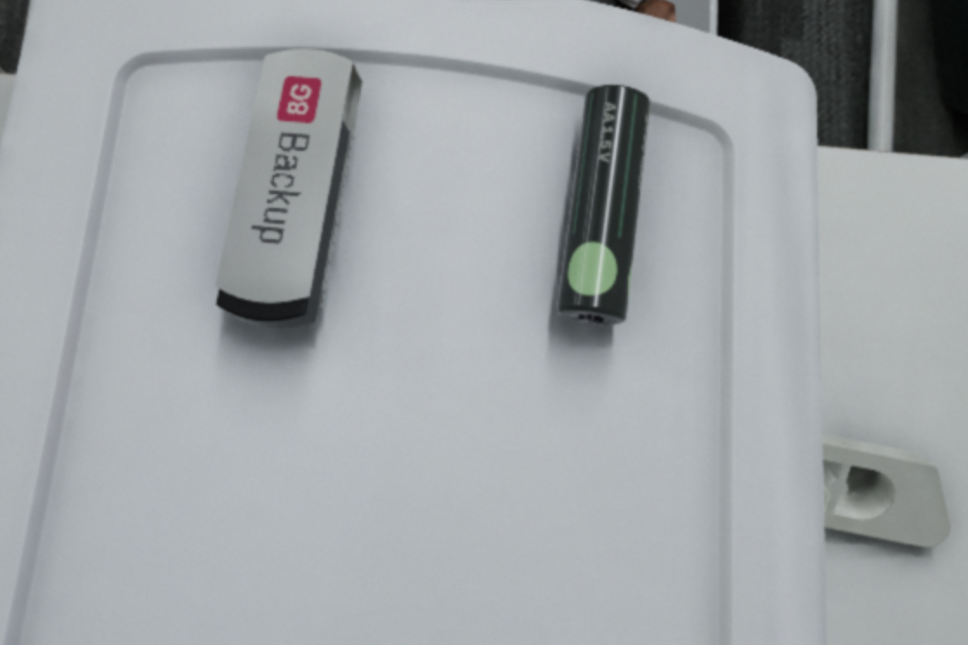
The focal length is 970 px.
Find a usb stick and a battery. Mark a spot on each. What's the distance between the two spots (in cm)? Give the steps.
Usb stick: pixel (297, 229), depth ≈ 18.8 cm
Battery: pixel (608, 186), depth ≈ 19.9 cm
Gap in the image plane ≈ 6.2 cm
Depth gap = 19.9 - 18.8 = 1.1 cm
Total distance = sqrt(gap in the image plane^2 + depth gap^2) = sqrt(6.2^2 + 1.1^2) = 6.3 cm
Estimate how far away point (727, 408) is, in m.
0.21
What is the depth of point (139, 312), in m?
0.20
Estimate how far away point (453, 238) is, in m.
0.21
